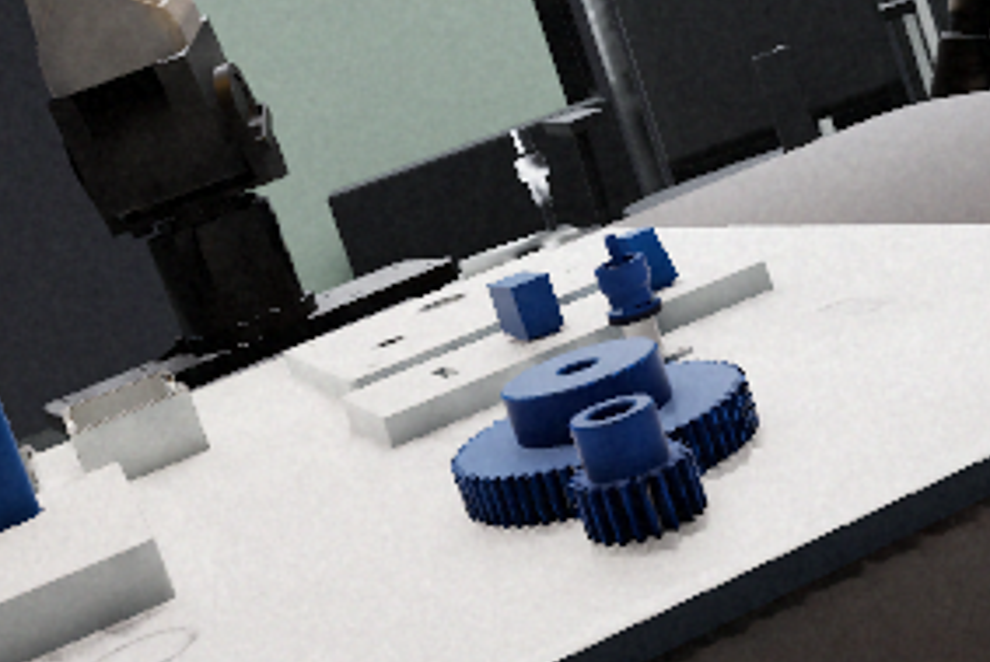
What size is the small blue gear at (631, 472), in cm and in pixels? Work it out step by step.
Actual span ≈ 2.5 cm
Edges: (608, 403), (652, 535)
Span in the image = √((652 − 608)² + (535 − 403)²) = 139 px
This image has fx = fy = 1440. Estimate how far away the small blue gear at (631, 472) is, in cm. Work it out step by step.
Distance from the camera = focal length × actual span / span in the image = 1440 × 2.5 / 139 = 25.9 cm
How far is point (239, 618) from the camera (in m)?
0.278
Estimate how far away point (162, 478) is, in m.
0.433
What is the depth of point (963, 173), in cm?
49.8
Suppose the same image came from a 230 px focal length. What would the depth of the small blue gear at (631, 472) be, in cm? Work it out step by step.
Distance from the camera = focal length × actual span / span in the image = 230 × 2.5 / 139 = 4.1 cm
